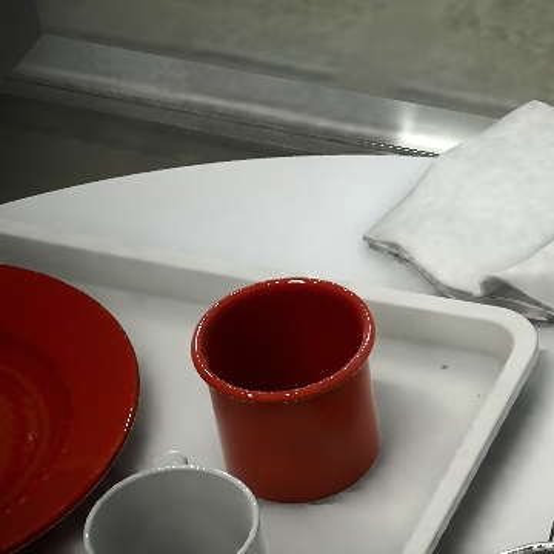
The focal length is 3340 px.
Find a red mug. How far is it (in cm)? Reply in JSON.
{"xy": [285, 447], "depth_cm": 164.4}
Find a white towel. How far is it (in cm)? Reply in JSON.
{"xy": [493, 213], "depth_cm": 180.6}
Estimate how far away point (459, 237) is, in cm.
179.3
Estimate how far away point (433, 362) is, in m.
1.75
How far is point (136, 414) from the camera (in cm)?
173.8
